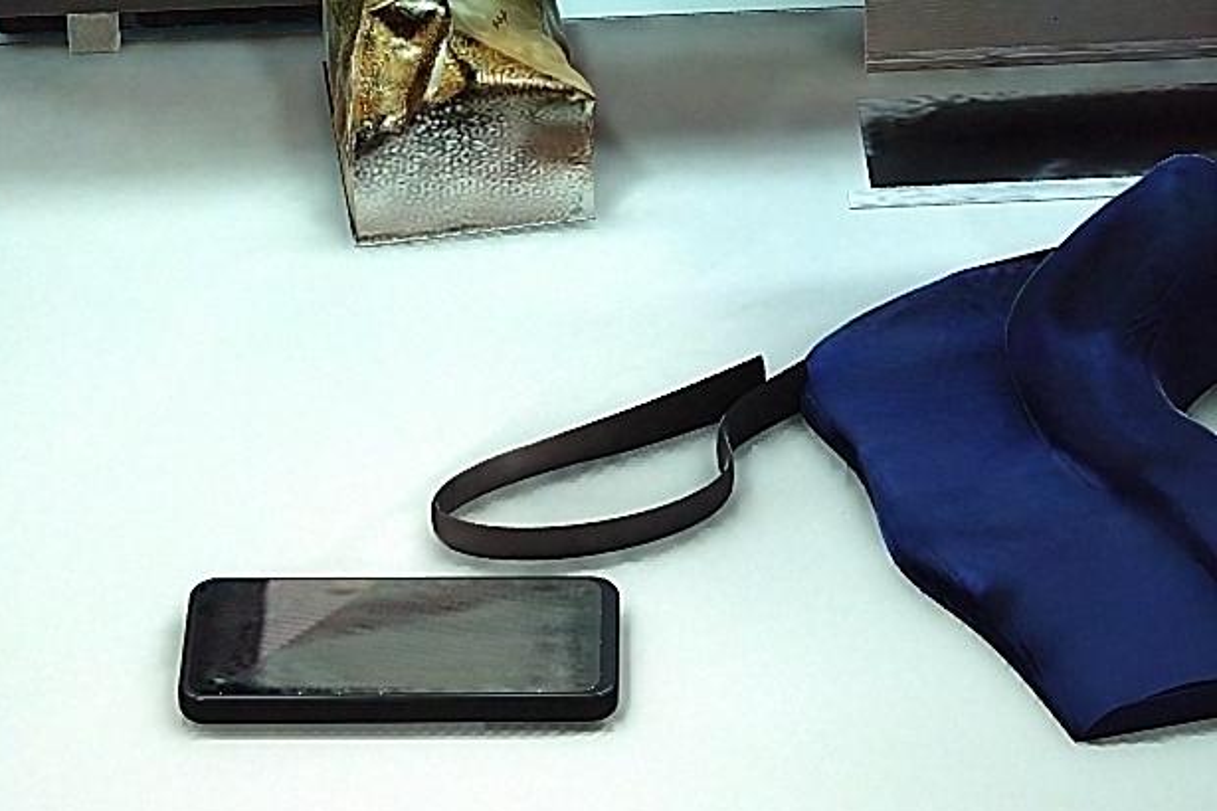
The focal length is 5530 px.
**Give the depth of the phone relative to the camera.**
205 centimeters

**What is the longest dimension of the phone?**
16 centimeters

**Let me know the depth of the dark blue folded fabric.**
211 centimeters

**Could you tell me how far apart the dark blue folded fabric at pixel column 1041, row 453 and the foil bag at pixel column 450, row 72 really are?**
31 centimeters

